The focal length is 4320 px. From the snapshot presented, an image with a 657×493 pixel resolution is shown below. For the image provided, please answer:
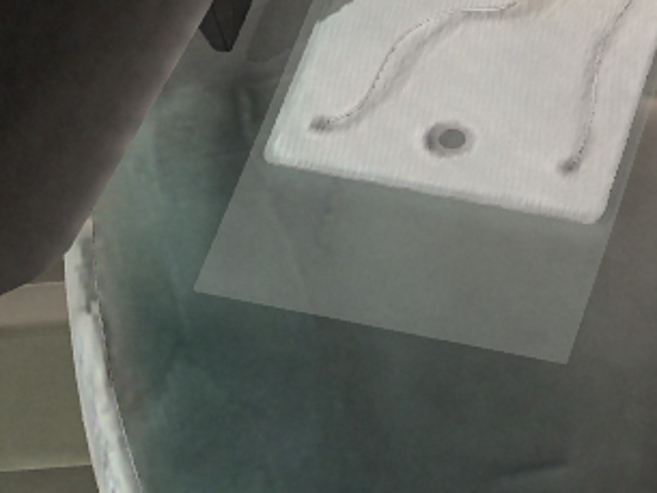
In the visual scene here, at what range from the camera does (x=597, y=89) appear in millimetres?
701

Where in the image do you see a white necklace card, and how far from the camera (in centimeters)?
(401,134), 69.5 centimeters

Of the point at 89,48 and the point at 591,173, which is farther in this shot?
the point at 591,173

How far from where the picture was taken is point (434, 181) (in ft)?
2.26

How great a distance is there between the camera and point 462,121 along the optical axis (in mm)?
697

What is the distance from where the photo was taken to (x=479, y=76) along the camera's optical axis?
0.70m

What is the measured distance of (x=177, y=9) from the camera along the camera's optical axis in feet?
0.88

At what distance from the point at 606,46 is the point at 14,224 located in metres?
0.45

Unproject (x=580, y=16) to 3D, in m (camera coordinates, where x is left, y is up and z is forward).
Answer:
(-0.042, 0.038, 0.713)

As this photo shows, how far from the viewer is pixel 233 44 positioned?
70.3 centimetres

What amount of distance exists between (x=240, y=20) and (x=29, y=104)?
17.57 inches

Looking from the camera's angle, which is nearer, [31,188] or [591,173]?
[31,188]

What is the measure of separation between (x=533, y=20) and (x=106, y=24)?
1.493 ft

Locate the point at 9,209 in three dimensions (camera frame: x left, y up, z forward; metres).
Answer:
(0.020, 0.002, 0.266)

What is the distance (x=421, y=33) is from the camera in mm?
711

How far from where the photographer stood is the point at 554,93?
2.298 ft
